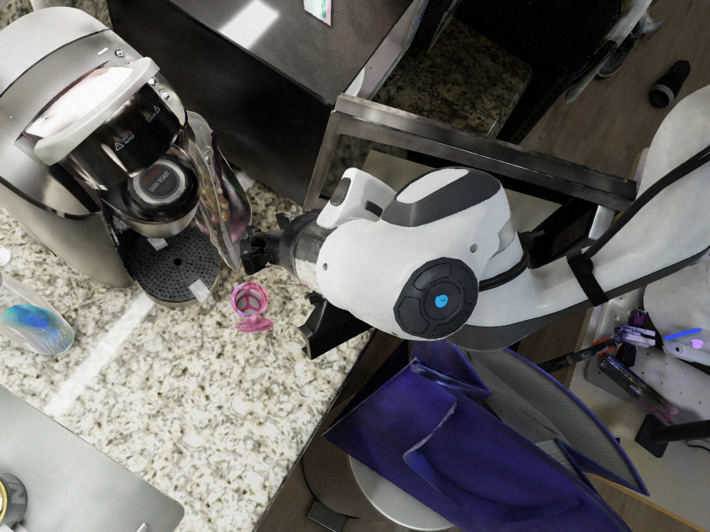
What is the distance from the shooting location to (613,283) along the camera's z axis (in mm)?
548

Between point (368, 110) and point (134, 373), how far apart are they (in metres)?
0.465

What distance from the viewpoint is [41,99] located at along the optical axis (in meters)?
0.597

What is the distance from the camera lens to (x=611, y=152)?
223.4 cm

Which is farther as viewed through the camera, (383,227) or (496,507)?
(496,507)

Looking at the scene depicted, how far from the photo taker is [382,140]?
71.2 cm

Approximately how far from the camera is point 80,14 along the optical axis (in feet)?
2.137

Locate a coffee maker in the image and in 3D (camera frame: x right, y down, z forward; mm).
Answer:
(57, 156), at (-261, -96, 538)

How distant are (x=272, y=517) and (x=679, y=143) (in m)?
1.414

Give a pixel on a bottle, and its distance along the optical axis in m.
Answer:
(22, 323), 0.675 m

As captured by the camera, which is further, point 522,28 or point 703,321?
point 522,28

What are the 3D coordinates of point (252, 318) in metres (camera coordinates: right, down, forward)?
(-0.135, 0.069, 0.802)

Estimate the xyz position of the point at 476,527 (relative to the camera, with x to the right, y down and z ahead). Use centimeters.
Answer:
(19.8, 42.5, 99.5)

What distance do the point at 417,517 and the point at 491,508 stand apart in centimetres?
18.7

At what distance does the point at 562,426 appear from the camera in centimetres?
88.5

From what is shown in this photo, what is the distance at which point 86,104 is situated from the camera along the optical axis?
1.856ft

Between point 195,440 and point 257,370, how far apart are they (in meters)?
0.122

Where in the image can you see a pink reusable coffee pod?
(247, 303)

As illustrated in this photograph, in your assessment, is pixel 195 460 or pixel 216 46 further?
pixel 195 460

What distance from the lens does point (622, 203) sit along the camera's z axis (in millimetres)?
736
